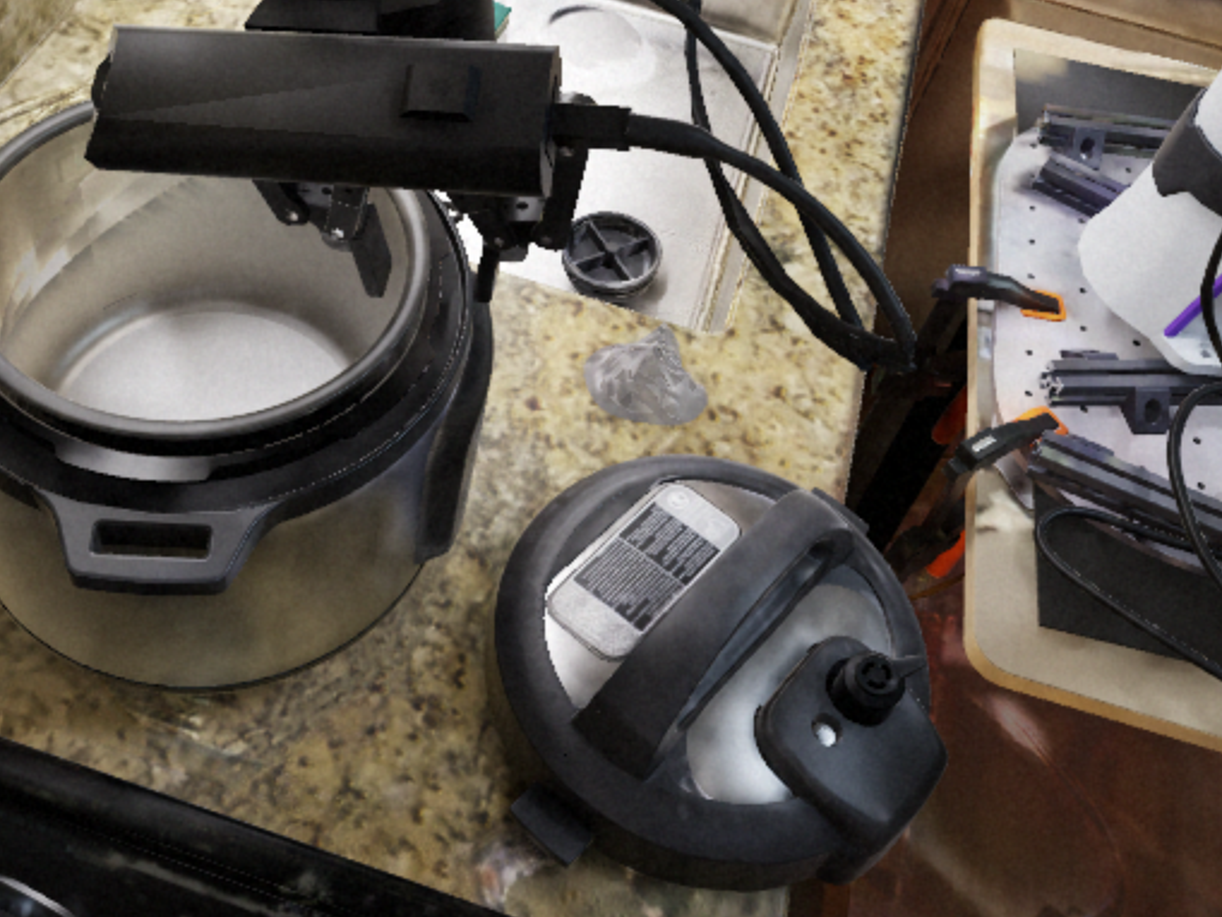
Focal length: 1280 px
Q1. Measure the width of the cooker lid located at (714,670) from the image. (in centimetres)
A1. about 20.8 cm

